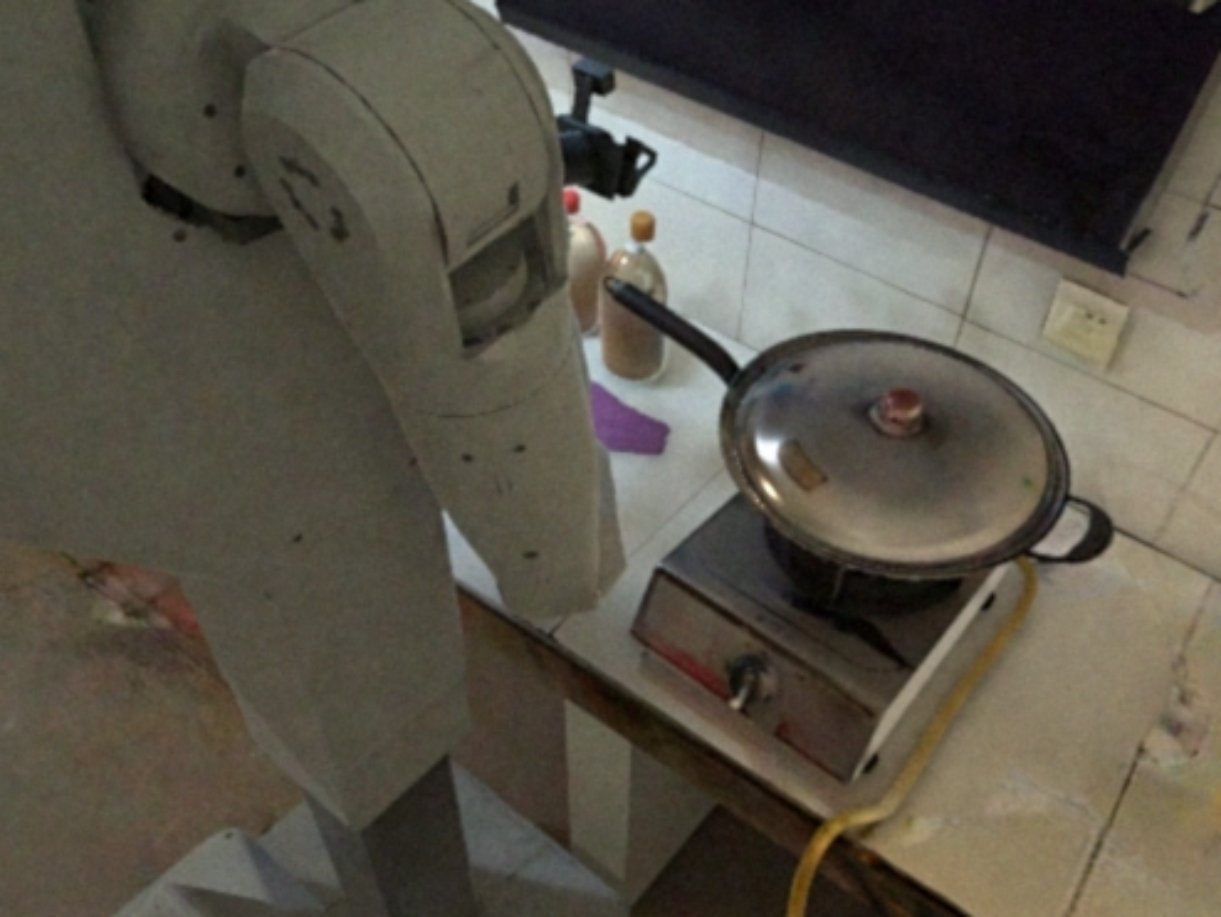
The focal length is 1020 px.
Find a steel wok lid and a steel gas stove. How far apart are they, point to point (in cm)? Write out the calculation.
Steel wok lid: at (824, 456), depth ~ 99.6 cm
Steel gas stove: at (747, 638), depth ~ 103.1 cm
Difference in the image plane ~ 20.0 cm
Depth difference = 103.1 - 99.6 = 3.5 cm
Total distance = sqrt(difference in the image plane**2 + depth difference**2) = sqrt(20.0**2 + 3.5**2) = 20.3 cm
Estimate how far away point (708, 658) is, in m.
1.06
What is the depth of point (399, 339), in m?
0.51
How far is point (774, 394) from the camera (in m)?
1.07
